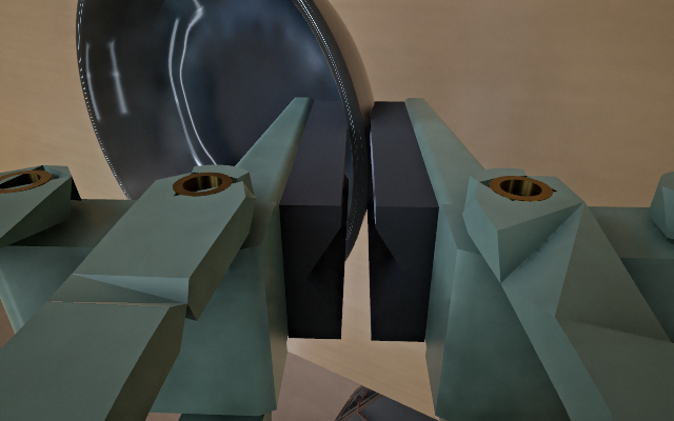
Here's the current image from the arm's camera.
Which is the far one, point (320, 32) or point (256, 6)?
Point (256, 6)
How far is point (151, 278) from me, looking through this camera (meters)?
0.034 metres
How far away does point (405, 305) sit from the point where this was shot (meters)?
0.063 metres
How far does point (320, 32) sit from point (138, 158) (meters)?
0.085 metres
